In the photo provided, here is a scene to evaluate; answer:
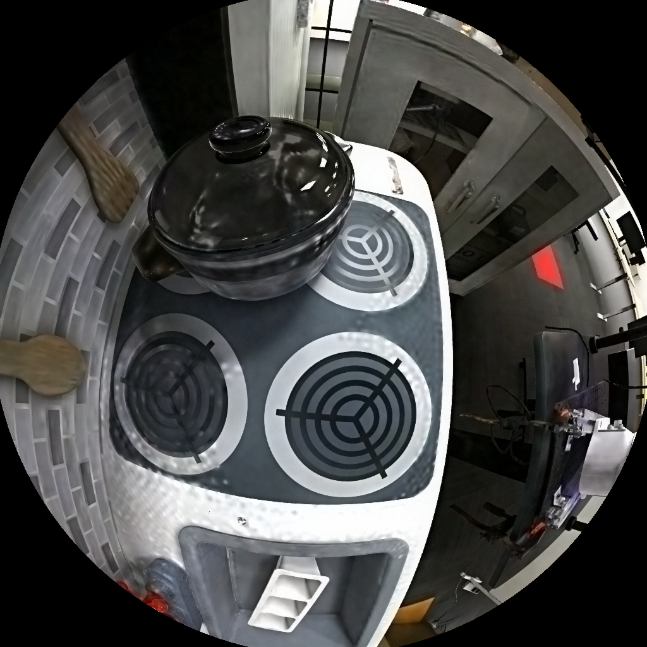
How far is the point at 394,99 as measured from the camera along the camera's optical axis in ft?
0.96

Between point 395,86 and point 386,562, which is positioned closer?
point 386,562

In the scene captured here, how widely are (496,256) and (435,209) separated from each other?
1.378 feet

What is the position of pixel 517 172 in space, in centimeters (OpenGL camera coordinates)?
(52.1, 40.7, -35.9)

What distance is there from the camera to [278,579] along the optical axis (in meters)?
0.12

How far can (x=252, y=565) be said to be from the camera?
0.15 metres

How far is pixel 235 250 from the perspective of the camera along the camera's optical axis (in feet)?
0.29

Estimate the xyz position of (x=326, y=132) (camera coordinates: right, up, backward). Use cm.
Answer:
(0.3, 14.3, -13.0)

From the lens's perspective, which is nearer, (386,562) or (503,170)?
(386,562)

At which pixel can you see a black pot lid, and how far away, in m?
(224,172), 0.083 m

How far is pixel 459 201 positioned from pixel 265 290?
655 millimetres

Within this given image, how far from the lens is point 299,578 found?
0.13 m

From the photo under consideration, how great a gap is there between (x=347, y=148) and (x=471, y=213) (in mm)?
685

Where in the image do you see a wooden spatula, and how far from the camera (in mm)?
(110, 177), 89 mm

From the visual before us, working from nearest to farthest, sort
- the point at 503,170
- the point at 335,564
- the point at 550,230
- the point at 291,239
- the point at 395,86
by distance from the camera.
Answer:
the point at 291,239, the point at 335,564, the point at 395,86, the point at 503,170, the point at 550,230

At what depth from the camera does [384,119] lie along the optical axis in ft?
1.14

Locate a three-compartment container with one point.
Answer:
(301, 579)

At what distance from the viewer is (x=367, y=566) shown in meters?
0.13

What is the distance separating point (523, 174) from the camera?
35.6 cm

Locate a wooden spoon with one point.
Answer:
(70, 357)

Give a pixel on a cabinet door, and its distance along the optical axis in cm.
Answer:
(542, 200), 40.2 cm
